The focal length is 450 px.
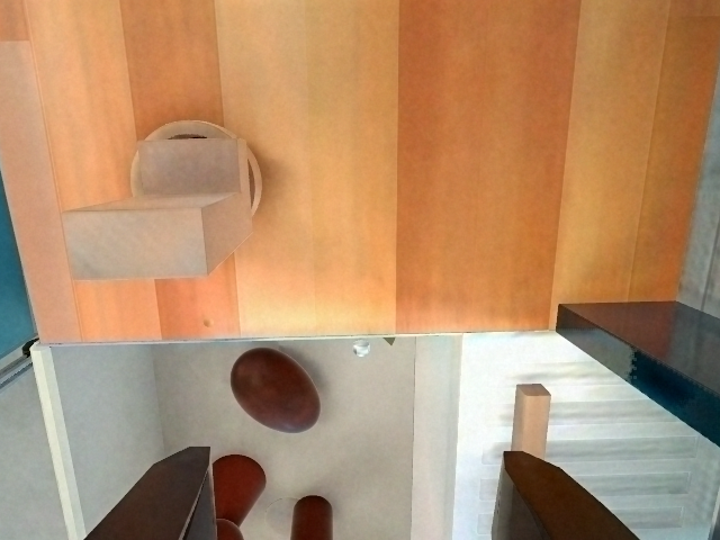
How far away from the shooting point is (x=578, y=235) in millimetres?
170

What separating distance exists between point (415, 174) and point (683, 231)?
0.337ft

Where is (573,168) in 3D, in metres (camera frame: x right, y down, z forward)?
(0.076, -0.036, 0.164)

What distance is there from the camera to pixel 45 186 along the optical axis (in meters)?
0.153

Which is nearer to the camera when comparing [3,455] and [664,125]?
[664,125]

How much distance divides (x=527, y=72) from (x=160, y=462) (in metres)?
0.157

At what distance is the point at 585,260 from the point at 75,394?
21.4 centimetres

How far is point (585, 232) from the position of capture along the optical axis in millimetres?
170

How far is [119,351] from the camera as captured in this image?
0.227m

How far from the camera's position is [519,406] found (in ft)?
0.592

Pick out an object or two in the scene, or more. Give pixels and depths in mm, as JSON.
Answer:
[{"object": "thin light wooden stick", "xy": [522, 440], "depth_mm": 179}, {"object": "dark brown egg", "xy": [284, 395], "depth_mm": 238}]

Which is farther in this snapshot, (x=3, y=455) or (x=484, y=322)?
(x=3, y=455)

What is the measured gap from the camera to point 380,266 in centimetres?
16.8

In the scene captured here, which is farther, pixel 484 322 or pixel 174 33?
pixel 484 322

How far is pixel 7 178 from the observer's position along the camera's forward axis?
0.151 metres

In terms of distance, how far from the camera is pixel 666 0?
0.501 feet

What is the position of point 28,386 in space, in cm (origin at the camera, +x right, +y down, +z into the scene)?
(-56.2, 19.8, 73.6)

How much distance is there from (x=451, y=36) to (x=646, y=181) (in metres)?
0.087
